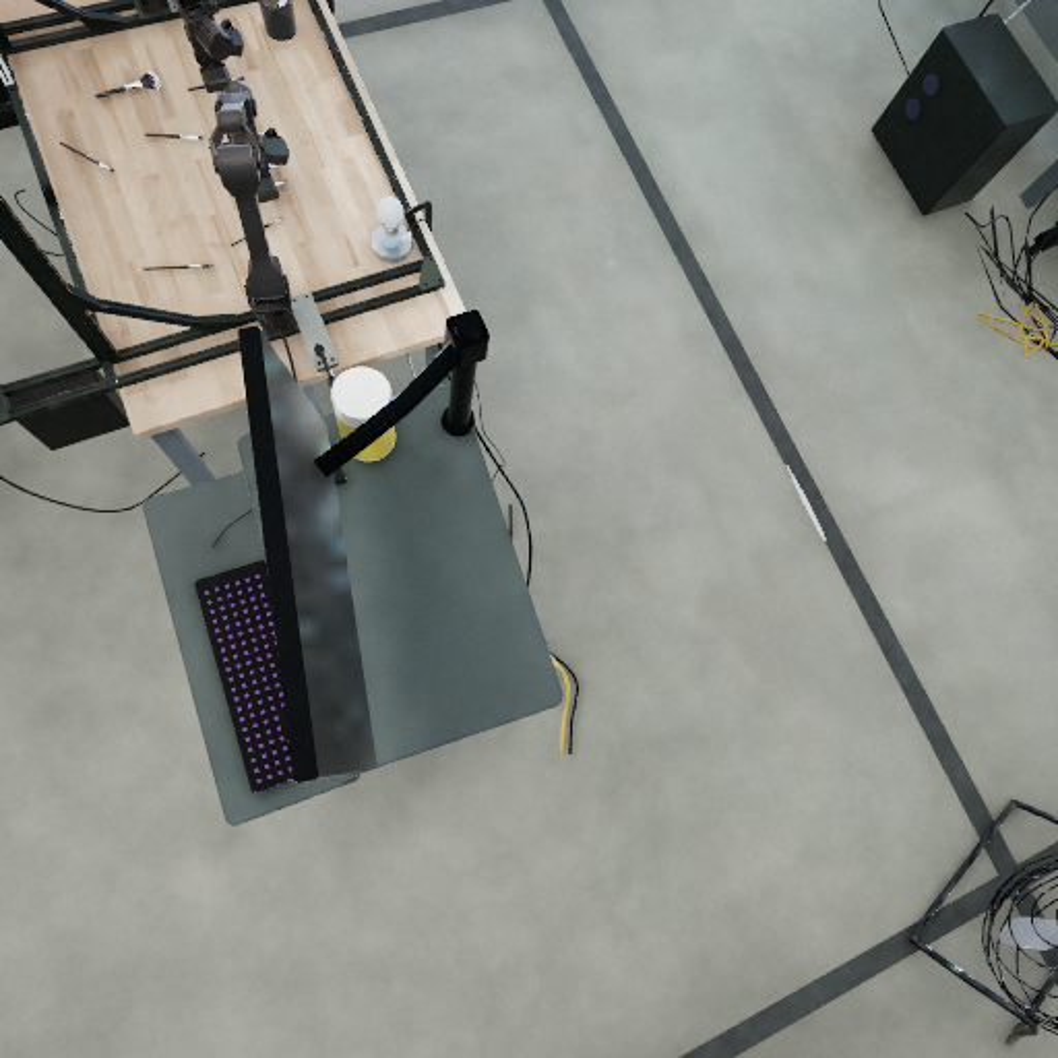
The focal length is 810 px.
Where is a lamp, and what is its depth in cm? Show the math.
Location: (391, 244)
Edges: (371, 243), (412, 243)
Apparent span = 412 - 371 = 41 px
True span ~ 9.4 cm
Depth = focal length * true span / apparent span = 810 * 9.4 / 41 = 185.7 cm
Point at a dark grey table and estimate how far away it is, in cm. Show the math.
Location: (403, 627)
Edges: (165, 592), (506, 521)
Apparent span = sqrt((506 - 165)**2 + (592 - 521)**2) = 348 px
True span ~ 69.4 cm
Depth = focal length * true span / apparent span = 810 * 69.4 / 348 = 161.5 cm
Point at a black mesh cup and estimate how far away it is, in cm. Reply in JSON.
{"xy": [279, 23], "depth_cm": 199.6}
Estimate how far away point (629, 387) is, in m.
2.741
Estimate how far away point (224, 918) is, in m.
2.158
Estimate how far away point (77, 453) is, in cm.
244.8
